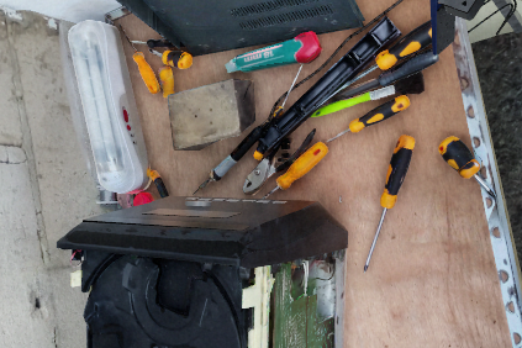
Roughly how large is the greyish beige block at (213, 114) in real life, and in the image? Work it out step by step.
Real span ≈ 13.6 cm
Edges: (170, 125), (255, 104)
Span in pixels = sqrt((255 - 170)^2 + (125 - 104)^2) = 88 px
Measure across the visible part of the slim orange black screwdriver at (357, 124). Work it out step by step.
Real span ≈ 13.2 cm
Edges: (325, 140), (408, 99)
Span in pixels = sqrt((408 - 325)^2 + (140 - 99)^2) = 93 px
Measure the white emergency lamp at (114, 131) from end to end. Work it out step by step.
Real span ≈ 30.3 cm
Edges: (91, 19), (128, 193)
Span in pixels = sqrt((128 - 91)^2 + (193 - 19)^2) = 178 px
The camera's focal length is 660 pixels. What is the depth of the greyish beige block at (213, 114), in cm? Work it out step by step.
Depth = focal length * real span / span in pixels = 660 * 13.6 / 88 = 102.0 cm
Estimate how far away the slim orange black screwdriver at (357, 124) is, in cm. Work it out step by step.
Depth = focal length * real span / span in pixels = 660 * 13.2 / 93 = 93.7 cm
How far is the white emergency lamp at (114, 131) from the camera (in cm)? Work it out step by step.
Depth = focal length * real span / span in pixels = 660 * 30.3 / 178 = 112.3 cm
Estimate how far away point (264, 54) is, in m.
1.00
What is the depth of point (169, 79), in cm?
110.1
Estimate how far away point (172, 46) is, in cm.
110.1
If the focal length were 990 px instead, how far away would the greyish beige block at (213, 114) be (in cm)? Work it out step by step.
Depth = focal length * real span / span in pixels = 990 * 13.6 / 88 = 153.0 cm
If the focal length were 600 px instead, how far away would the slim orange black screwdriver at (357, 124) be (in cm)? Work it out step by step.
Depth = focal length * real span / span in pixels = 600 * 13.2 / 93 = 85.2 cm
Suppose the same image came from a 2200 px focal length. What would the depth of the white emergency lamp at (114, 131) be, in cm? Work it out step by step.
Depth = focal length * real span / span in pixels = 2200 * 30.3 / 178 = 374.5 cm
